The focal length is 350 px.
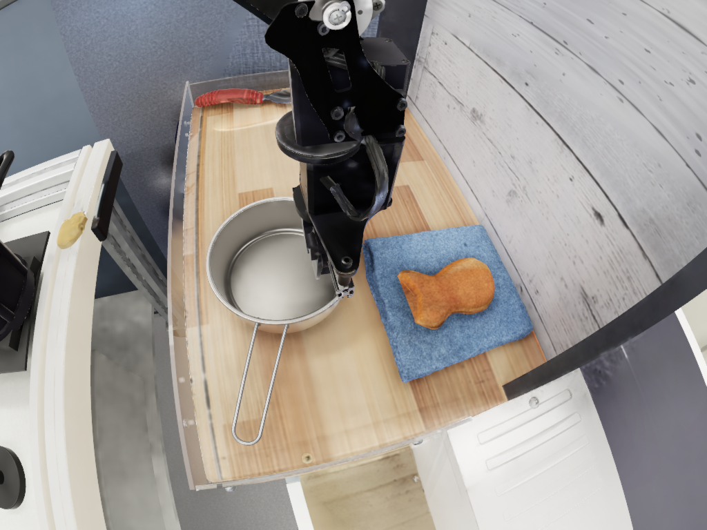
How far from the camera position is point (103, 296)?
0.672m

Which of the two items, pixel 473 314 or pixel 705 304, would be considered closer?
pixel 473 314

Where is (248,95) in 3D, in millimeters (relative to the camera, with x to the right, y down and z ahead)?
(-120, -194, 353)

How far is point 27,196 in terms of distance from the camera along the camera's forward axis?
0.988 ft

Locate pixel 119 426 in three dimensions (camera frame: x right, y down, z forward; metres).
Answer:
(-0.324, 0.224, 0.371)

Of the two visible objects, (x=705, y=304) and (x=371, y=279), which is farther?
(x=705, y=304)

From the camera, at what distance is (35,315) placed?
9.58 inches

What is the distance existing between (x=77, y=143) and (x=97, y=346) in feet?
1.209

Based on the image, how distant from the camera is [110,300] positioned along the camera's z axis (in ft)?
1.862

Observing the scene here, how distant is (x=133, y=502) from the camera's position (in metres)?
0.325

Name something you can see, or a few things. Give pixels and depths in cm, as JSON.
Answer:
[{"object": "silver metal pan", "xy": [287, 290], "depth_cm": 24.4}, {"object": "orange fish", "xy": [467, 282], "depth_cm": 23.4}, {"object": "spoon", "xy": [246, 96], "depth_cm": 35.3}]

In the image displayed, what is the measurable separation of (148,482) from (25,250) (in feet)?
1.229

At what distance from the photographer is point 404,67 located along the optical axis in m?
0.113

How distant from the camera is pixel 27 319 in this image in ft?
0.655

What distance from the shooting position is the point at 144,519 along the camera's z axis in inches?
12.98

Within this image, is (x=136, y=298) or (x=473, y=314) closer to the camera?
(x=473, y=314)

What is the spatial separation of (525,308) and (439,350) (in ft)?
0.269

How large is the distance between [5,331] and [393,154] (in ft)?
1.033
